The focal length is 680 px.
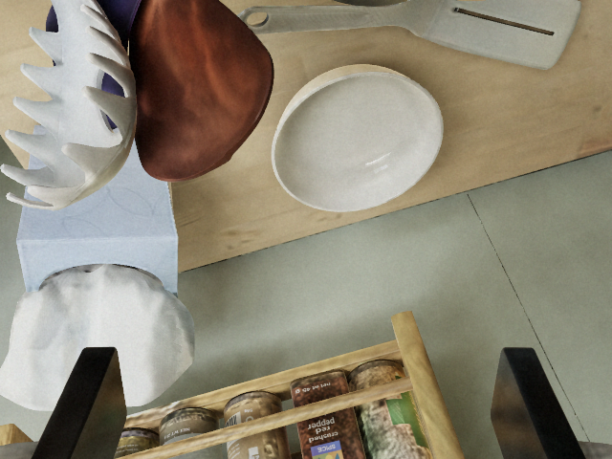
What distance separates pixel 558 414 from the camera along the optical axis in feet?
0.427

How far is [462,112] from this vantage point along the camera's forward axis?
62.2 cm

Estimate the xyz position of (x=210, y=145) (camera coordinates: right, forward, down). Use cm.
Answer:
(-3.4, 24.4, -3.0)

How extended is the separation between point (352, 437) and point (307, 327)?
0.560 feet

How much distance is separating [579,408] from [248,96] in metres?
0.409

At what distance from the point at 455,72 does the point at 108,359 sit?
0.504 meters

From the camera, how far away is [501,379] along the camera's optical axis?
15.0 centimetres

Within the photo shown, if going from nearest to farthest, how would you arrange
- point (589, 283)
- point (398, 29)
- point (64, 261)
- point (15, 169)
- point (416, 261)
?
1. point (15, 169)
2. point (64, 261)
3. point (398, 29)
4. point (589, 283)
5. point (416, 261)

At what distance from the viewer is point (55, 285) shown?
0.507 meters

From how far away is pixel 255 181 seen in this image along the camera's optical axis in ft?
2.096

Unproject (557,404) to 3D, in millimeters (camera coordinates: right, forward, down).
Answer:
(49, 133, 34)

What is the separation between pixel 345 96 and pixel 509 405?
0.462 meters

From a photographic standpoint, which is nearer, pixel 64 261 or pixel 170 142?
pixel 170 142

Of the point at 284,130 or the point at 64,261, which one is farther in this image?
the point at 284,130

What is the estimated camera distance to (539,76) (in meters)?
0.608

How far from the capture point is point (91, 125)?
26.3 cm

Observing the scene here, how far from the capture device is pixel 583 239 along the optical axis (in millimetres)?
628
